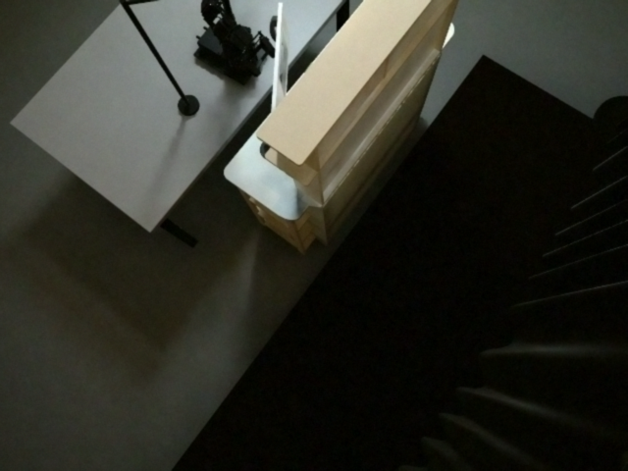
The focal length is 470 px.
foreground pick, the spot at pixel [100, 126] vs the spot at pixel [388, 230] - The spot at pixel [100, 126].
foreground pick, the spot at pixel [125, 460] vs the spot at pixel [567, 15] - The spot at pixel [125, 460].
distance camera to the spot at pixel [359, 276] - 6.0ft.
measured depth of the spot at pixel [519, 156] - 6.3ft.
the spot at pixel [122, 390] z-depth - 5.9ft.
